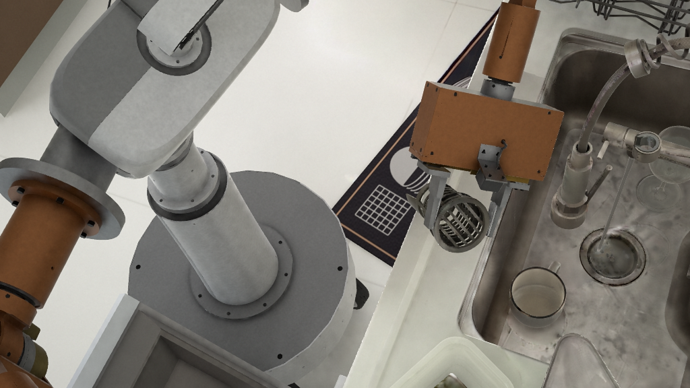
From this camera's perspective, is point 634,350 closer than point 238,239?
Yes

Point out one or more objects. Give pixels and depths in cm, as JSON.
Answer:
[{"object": "cream mug", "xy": [544, 303], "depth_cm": 132.0}, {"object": "dark grey cage filter", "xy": [476, 215], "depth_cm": 90.9}, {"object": "steel tap", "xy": [579, 166], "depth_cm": 94.4}, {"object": "sink drain strainer", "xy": [608, 264], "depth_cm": 143.9}]

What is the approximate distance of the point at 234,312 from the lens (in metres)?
1.798

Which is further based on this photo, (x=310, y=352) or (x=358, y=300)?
(x=358, y=300)

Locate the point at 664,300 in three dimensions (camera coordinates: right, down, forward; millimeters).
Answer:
(564, 187, 1368)

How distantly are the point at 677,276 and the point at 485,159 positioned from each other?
704 millimetres

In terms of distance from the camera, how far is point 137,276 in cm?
188.9

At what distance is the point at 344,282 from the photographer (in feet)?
5.934

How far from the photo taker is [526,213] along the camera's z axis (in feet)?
4.828

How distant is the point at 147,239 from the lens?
1935mm

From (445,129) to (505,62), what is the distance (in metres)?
0.097

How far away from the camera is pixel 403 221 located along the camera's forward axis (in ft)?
7.389

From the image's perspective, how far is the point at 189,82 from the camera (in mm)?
952

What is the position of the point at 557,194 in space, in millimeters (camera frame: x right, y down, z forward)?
(283, 0, 1034)

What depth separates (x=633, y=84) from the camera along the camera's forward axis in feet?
4.725

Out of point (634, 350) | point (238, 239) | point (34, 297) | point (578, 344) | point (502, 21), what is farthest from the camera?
point (238, 239)

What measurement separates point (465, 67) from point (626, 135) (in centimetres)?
147.7

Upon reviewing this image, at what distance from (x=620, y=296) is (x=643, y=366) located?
127mm
